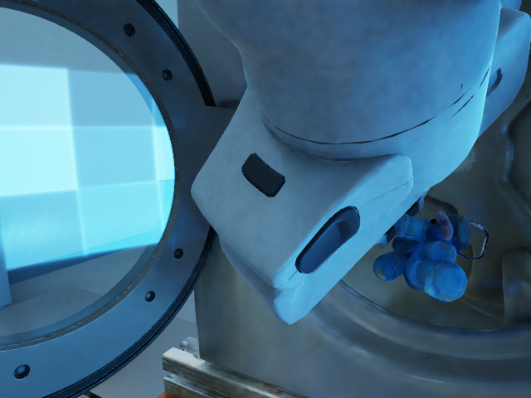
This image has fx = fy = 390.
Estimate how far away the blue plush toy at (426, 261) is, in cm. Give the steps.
True size: about 5.8 cm
Endpoints: (412, 288), (452, 214)
Apparent size = sqrt((452 - 412)^2 + (288 - 214)^2) = 84 px
Depth = focal length * true size / apparent size = 390 * 5.8 / 84 = 26.9 cm
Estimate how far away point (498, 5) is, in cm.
11.6
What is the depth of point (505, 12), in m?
0.183
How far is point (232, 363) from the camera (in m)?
0.325
